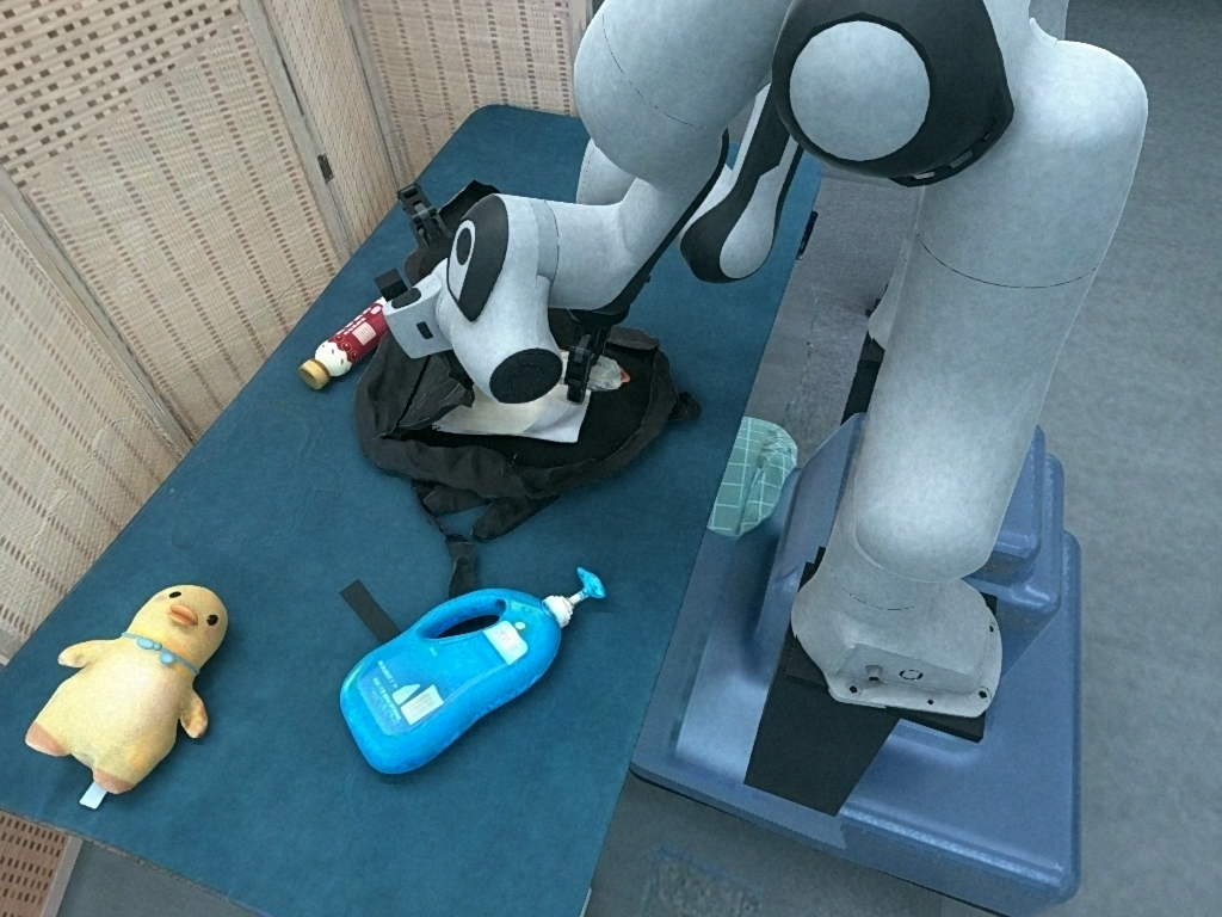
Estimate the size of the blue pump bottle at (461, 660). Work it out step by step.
Physical span: about 23.3 cm
Edges: (355, 739), (541, 602)
Span in pixels = sqrt((541 - 355)^2 + (739 - 602)^2) = 231 px
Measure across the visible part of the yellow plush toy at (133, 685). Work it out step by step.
Physical span: about 13.1 cm
Edges: (99, 640), (175, 740)
Span in pixels = sqrt((175 - 99)^2 + (740 - 640)^2) = 126 px
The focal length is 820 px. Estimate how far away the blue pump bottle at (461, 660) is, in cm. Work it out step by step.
Distance from the camera = focal length * physical span / span in pixels = 820 * 23.3 / 231 = 82.7 cm
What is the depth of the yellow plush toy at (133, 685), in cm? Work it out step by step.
Distance from the camera = focal length * physical span / span in pixels = 820 * 13.1 / 126 = 85.3 cm
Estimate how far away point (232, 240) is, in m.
1.269
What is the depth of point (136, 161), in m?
1.102
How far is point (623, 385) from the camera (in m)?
1.148
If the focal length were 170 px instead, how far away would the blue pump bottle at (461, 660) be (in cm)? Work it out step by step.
Distance from the camera = focal length * physical span / span in pixels = 170 * 23.3 / 231 = 17.1 cm
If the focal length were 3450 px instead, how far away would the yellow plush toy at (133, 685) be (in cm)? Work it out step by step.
Distance from the camera = focal length * physical span / span in pixels = 3450 * 13.1 / 126 = 358.7 cm
